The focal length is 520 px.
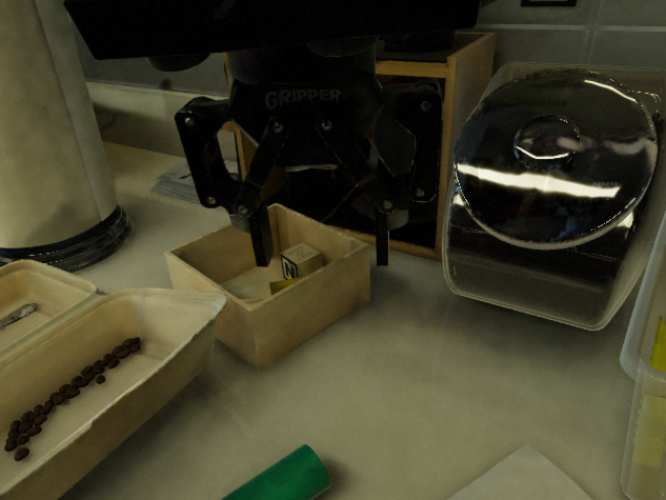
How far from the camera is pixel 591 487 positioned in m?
0.317

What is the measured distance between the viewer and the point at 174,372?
34.2cm

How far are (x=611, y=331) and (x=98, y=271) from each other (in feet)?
1.661

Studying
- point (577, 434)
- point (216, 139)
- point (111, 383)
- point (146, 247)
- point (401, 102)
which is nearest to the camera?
point (401, 102)

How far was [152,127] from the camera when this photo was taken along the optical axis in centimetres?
86.4

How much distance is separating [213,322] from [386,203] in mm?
157

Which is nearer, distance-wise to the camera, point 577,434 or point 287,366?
point 577,434

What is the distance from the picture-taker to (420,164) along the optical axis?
0.912ft

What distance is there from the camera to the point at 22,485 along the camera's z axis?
25.9 cm

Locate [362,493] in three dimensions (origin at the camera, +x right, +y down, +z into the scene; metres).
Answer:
(0.018, 0.151, 0.318)

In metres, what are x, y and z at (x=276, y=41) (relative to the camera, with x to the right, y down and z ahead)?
(-0.019, -0.070, 0.175)

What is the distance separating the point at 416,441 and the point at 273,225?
0.273 meters

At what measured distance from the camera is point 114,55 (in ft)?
0.596

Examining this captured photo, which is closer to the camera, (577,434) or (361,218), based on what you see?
(577,434)

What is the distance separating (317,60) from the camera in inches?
9.29

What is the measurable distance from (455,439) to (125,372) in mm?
255

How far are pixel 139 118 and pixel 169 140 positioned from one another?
0.234 ft

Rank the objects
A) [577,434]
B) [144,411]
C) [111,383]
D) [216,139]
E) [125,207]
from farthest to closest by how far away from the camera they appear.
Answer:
[125,207]
[111,383]
[577,434]
[144,411]
[216,139]

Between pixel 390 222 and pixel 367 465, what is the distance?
0.160 meters

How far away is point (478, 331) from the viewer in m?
0.446

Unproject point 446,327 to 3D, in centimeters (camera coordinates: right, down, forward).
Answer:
(9.8, 6.8, 45.1)

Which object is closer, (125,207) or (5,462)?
(5,462)

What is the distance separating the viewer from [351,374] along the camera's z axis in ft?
1.337
